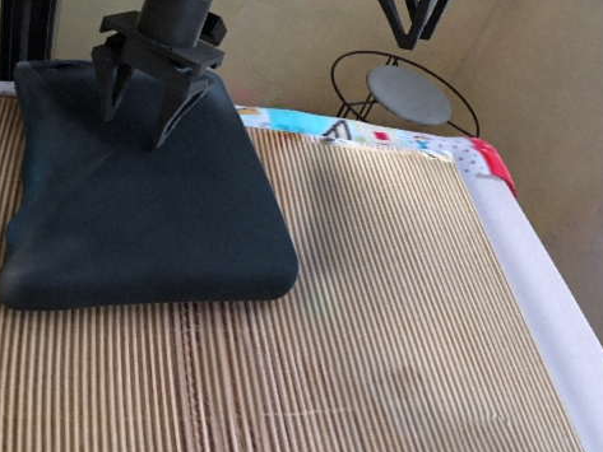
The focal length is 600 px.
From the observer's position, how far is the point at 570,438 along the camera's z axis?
539mm

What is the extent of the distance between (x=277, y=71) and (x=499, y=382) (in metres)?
1.070

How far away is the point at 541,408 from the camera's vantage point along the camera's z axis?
0.558m

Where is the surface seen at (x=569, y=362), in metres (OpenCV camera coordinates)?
(0.292, 0.154, 0.601)

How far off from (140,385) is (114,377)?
0.023m

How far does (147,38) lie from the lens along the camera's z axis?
18.53 inches

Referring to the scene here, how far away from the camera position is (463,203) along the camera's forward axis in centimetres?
75.1

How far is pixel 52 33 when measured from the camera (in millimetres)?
963

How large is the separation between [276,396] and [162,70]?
11.38 inches

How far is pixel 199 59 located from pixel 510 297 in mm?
434

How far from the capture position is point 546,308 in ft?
2.133

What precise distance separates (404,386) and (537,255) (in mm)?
293

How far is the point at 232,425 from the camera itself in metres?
0.462

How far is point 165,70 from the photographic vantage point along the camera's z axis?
47.9 centimetres

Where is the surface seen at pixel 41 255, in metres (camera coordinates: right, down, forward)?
(-0.206, 0.025, 0.443)

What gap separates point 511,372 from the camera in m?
0.582

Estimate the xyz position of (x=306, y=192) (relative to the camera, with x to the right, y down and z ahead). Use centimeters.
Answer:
(0.6, -3.7, 67.5)

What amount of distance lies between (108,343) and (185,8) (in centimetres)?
28.2
